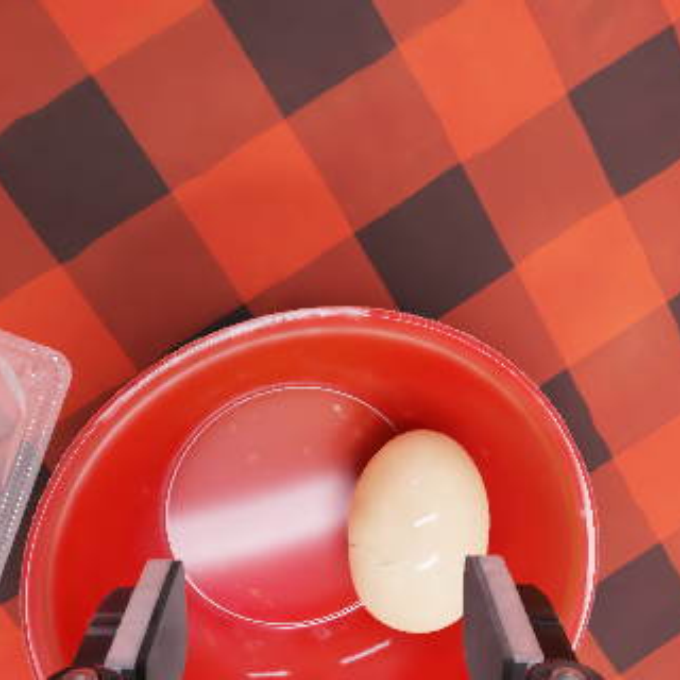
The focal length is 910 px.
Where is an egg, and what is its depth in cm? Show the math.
Pixel: (419, 504)
Endpoints: (418, 429), (418, 564)
Span in pixels = 564 - 429 = 135 px
Real span ≈ 4.1 cm
Distance from the camera = focal length × real span / span in pixels = 910 × 4.1 / 135 = 27.6 cm
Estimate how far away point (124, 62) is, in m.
0.264
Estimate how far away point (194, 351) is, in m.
0.231
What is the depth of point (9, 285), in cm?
27.3
